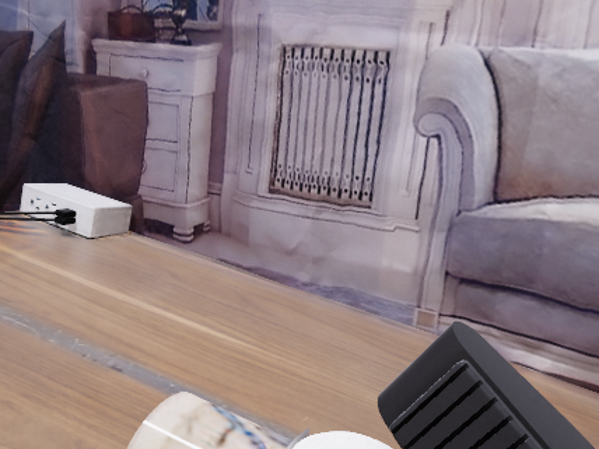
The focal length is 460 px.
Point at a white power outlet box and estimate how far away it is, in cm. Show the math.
Position in the image: (101, 214)
Opposite edges: (22, 193), (128, 228)
Apparent size = sqrt((128 - 22)**2 + (228 - 193)**2) = 112 px
Physical size ~ 15.5 cm
Distance = focal length * physical size / apparent size = 460 * 15.5 / 112 = 63.7 cm
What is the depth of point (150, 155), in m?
0.67
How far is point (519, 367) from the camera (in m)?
0.53
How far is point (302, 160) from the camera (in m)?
0.59
